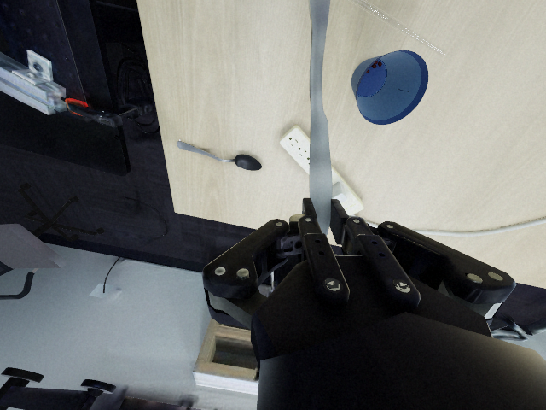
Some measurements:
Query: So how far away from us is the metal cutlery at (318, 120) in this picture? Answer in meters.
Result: Roughly 0.170 meters
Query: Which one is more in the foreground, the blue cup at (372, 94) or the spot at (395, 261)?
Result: The spot at (395, 261)
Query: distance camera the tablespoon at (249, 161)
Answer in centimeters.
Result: Roughly 47.6 centimeters
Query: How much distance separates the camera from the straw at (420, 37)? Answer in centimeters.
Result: Roughly 29.9 centimeters
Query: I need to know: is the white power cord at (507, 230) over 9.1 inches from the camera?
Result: Yes
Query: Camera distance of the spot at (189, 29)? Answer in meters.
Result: Roughly 0.339 meters
